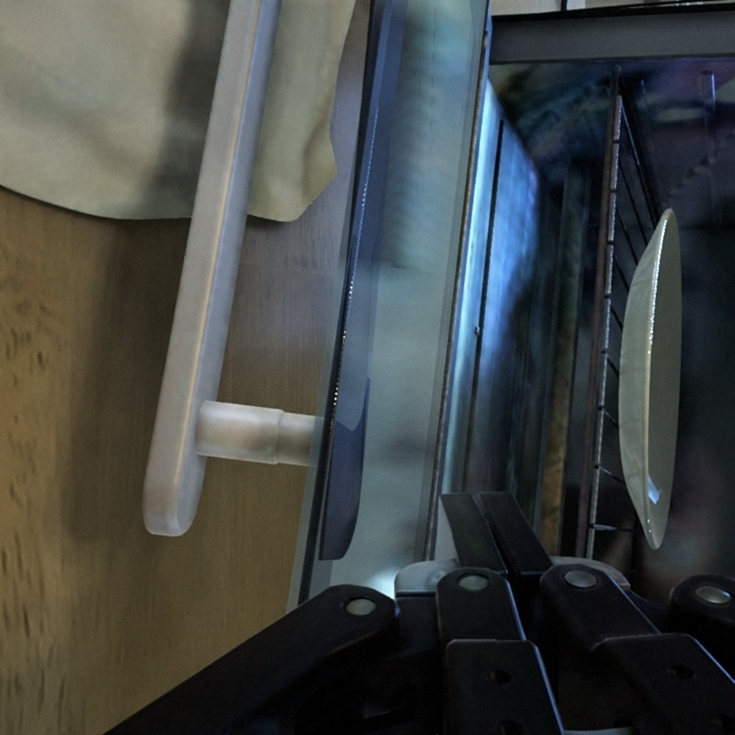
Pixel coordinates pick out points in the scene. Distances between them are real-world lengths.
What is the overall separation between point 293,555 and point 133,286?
123 millimetres

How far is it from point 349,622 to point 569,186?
1.241ft

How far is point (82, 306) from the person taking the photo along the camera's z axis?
18.4 cm

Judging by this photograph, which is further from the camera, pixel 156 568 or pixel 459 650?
pixel 156 568

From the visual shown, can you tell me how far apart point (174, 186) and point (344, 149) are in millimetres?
122

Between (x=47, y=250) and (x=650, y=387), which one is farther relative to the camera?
(x=650, y=387)

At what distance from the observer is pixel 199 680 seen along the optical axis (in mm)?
97

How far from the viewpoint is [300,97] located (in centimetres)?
25.3

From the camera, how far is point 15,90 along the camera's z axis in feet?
0.519

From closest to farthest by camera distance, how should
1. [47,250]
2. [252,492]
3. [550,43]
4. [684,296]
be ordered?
1. [47,250]
2. [252,492]
3. [550,43]
4. [684,296]

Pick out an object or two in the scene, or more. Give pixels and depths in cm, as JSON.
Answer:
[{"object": "white plate", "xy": [659, 320], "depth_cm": 44.8}, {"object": "oven rack", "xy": [617, 99], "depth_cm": 33.7}]

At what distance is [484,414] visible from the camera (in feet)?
1.242

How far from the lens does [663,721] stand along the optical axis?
8.4cm

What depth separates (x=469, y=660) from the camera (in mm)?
94

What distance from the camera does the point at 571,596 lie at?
0.381ft

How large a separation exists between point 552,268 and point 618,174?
70mm

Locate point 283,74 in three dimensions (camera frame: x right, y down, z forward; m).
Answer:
(-0.026, -0.091, 0.238)

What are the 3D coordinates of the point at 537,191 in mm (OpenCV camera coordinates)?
(100, -104, 454)
